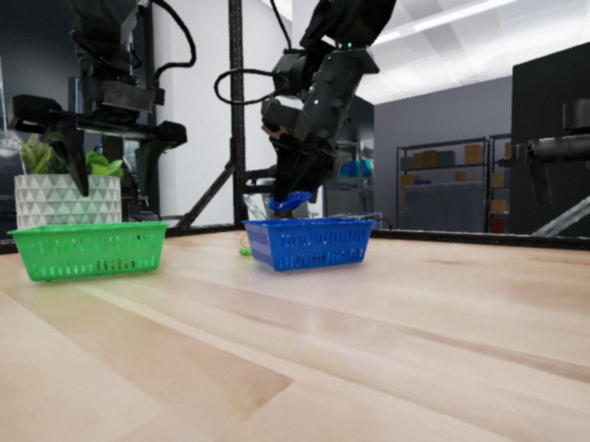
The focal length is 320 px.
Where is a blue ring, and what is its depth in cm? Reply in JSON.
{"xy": [298, 198], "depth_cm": 40.5}
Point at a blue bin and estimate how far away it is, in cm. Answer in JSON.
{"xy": [270, 248], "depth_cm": 36.4}
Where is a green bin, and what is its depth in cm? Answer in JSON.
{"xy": [49, 261], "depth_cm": 34.0}
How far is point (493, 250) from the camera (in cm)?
53.6
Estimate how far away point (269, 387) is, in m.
0.14
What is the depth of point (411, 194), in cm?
174.8
